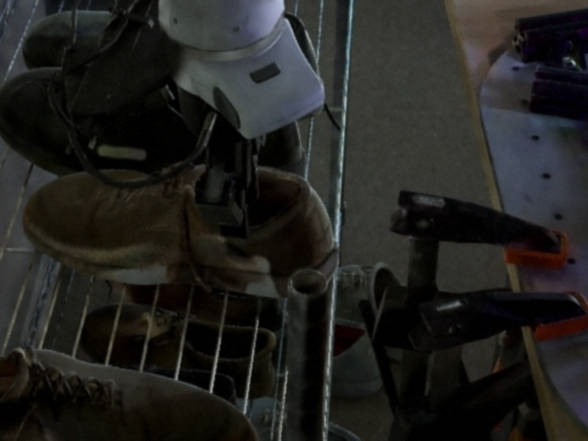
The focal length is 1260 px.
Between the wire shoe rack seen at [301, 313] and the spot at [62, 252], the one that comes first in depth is the wire shoe rack seen at [301, 313].
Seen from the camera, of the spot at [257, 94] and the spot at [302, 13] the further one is the spot at [302, 13].
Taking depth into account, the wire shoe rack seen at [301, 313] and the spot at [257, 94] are 20.5 centimeters apart.
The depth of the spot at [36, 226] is 112.9 centimeters.
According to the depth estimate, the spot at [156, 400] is 94.1 centimeters from the camera.
